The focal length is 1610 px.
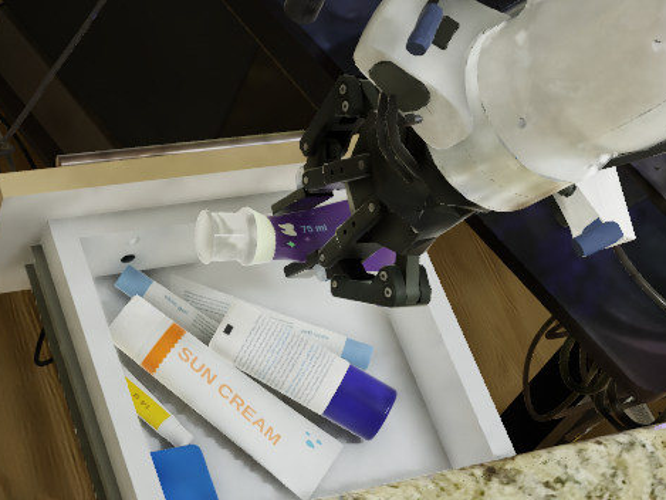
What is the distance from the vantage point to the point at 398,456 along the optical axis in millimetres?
1027

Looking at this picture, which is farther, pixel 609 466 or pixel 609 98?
pixel 609 466

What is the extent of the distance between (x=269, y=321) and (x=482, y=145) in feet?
0.897

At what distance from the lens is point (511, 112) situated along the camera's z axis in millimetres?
758

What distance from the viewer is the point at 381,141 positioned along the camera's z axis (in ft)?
2.627

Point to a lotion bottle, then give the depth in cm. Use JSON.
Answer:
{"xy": [304, 360], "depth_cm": 99.7}

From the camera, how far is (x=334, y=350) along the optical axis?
103.7 centimetres

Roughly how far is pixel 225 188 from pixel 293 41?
390mm

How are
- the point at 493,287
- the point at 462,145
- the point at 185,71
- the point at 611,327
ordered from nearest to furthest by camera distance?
the point at 462,145 → the point at 611,327 → the point at 185,71 → the point at 493,287

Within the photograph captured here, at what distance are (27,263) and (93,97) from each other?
2.635ft

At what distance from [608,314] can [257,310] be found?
263mm

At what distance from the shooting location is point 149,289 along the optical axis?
3.325ft

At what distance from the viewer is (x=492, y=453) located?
39.02 inches

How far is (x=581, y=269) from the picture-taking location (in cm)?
115.6

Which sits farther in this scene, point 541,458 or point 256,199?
point 256,199

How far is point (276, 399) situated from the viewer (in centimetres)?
100.5

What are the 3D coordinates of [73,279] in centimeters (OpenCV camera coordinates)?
(-15.6, 1.7, 96.0)

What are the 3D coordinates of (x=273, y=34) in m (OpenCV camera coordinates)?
(-0.052, -0.187, 1.399)
